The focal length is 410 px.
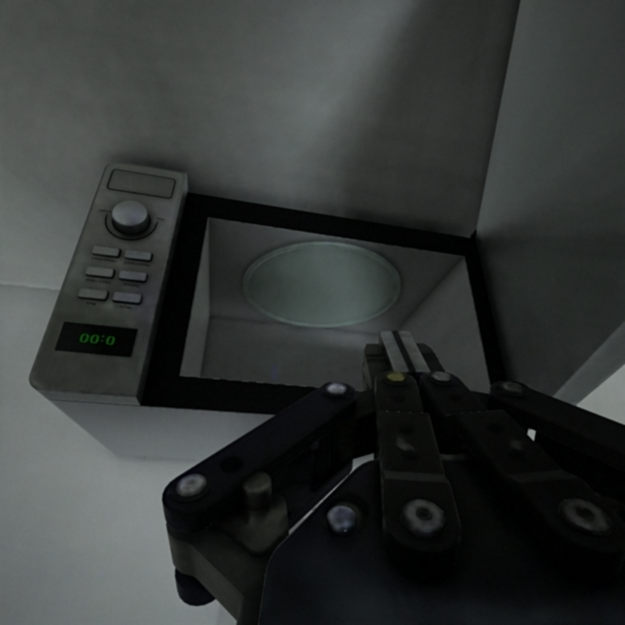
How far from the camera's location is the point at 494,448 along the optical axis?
0.277 feet

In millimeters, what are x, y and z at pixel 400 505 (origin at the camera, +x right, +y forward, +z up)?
(15, 69, -32)

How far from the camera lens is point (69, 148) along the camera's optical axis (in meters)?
0.42

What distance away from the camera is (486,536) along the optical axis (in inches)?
2.77

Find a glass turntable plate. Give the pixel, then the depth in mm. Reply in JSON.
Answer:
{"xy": [306, 281], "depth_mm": 534}

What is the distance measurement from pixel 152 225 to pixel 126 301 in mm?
84

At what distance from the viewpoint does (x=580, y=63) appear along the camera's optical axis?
8.30 inches

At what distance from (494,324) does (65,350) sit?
0.41m

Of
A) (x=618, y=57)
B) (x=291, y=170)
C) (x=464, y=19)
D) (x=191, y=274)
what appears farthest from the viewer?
(x=291, y=170)

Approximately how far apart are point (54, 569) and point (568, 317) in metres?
0.61

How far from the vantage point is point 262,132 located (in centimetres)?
40.0

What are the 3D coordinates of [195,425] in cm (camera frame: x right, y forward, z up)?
(-11.0, 38.8, -10.6)

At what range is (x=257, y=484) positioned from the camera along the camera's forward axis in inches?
3.32

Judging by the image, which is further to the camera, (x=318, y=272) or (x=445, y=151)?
(x=318, y=272)

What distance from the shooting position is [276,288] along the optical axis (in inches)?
21.67

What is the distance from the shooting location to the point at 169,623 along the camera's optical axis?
49.7 centimetres

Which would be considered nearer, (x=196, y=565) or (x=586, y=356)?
(x=196, y=565)

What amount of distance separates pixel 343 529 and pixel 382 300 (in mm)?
516
